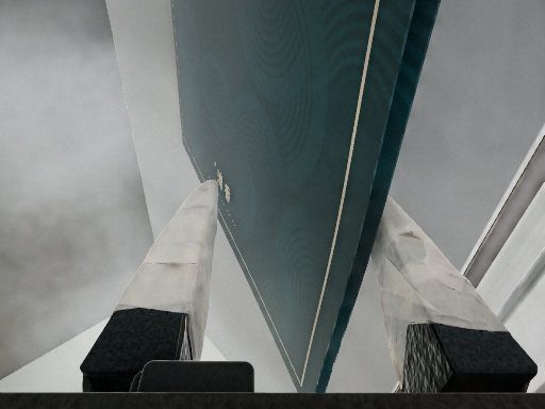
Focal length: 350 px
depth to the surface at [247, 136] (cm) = 19.4
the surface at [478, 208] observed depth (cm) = 19.5
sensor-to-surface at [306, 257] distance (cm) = 14.8
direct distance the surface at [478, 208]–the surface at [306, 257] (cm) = 11.2
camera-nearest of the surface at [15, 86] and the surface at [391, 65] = surface at [391, 65]
